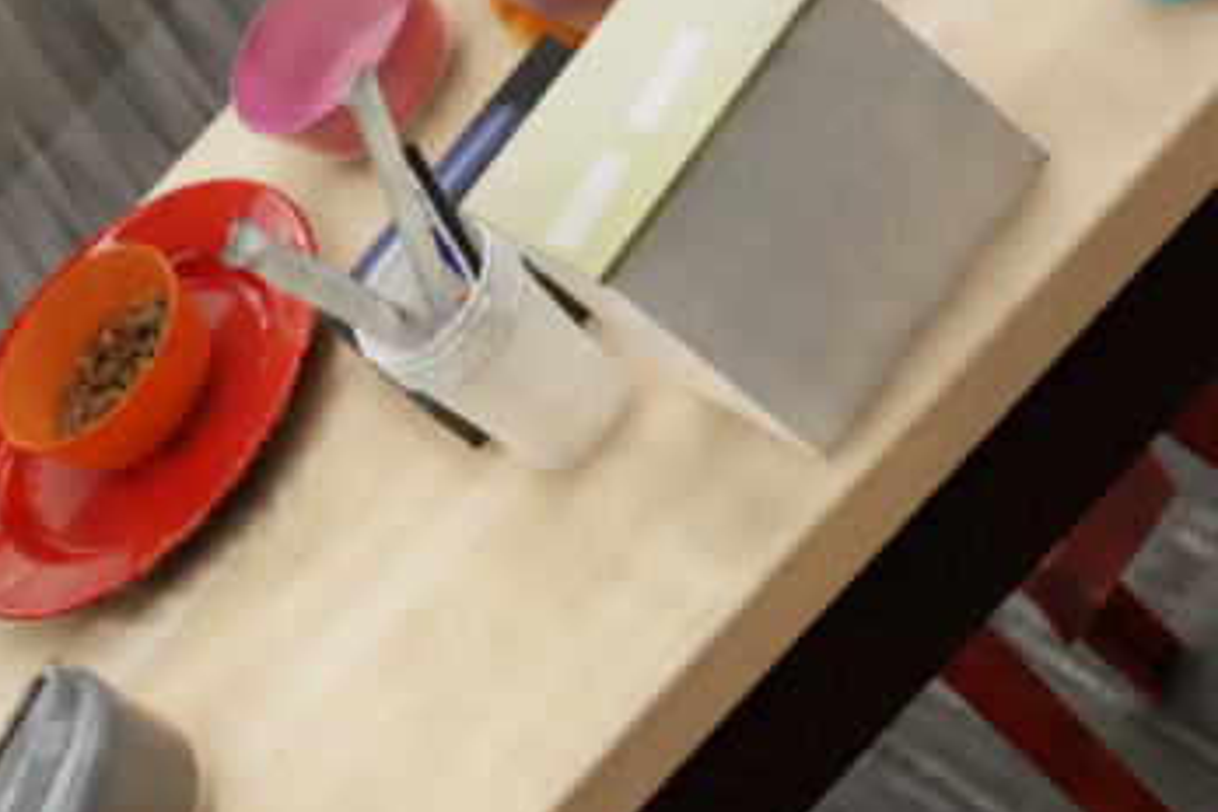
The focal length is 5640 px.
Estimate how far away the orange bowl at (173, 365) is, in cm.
289.5
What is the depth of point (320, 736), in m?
2.580
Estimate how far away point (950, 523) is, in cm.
246.6
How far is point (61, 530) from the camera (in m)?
2.811
